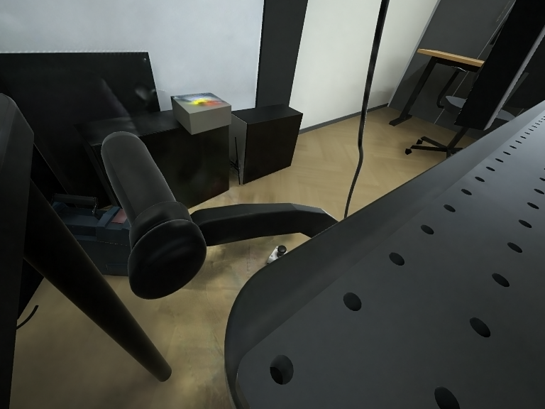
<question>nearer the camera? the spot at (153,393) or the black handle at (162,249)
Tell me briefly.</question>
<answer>The black handle at (162,249).</answer>
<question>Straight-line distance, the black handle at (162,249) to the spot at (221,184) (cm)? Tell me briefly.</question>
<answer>That's roughly 113.9 cm.</answer>
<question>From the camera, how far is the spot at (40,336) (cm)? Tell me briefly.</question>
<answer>That's 63.5 cm.</answer>
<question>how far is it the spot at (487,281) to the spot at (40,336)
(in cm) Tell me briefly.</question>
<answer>Close to 101.1 cm.</answer>
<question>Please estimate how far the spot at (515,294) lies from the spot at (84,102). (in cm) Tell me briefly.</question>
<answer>About 108.7 cm, straight-line.</answer>
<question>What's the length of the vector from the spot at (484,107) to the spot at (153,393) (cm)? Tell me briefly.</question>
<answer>Somewhere around 89.9 cm.</answer>
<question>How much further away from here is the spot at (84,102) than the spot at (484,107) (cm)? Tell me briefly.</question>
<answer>Looks like 52.4 cm.</answer>
